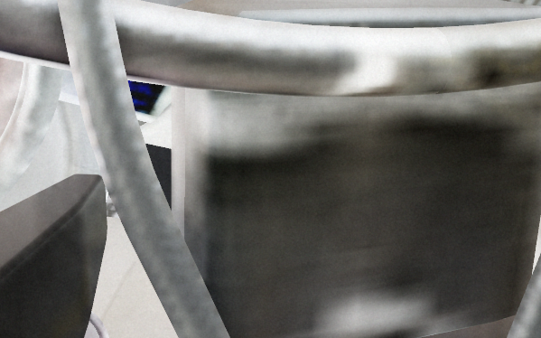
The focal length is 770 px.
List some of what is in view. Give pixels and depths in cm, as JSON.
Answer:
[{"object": "mesh strainer", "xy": [169, 258], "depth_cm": 5.3}]

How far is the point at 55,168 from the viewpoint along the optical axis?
452 mm

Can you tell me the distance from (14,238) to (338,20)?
0.04m

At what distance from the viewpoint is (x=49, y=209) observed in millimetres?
93

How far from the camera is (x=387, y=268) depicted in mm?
83

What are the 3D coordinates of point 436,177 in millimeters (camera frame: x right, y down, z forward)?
(18, 1, 82)

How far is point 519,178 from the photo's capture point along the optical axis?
0.285ft

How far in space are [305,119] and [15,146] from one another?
178mm

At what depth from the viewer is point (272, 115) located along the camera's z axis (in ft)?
0.24

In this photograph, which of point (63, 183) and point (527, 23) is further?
point (63, 183)

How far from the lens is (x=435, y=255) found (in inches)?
3.35

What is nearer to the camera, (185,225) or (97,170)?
(185,225)

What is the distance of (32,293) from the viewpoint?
0.08 m

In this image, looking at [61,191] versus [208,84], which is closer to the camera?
[208,84]

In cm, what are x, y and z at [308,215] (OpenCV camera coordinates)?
(0.4, 0.5, 7.7)

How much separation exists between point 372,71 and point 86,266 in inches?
1.95

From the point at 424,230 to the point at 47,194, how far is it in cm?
4.8

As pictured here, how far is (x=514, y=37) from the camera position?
76 mm
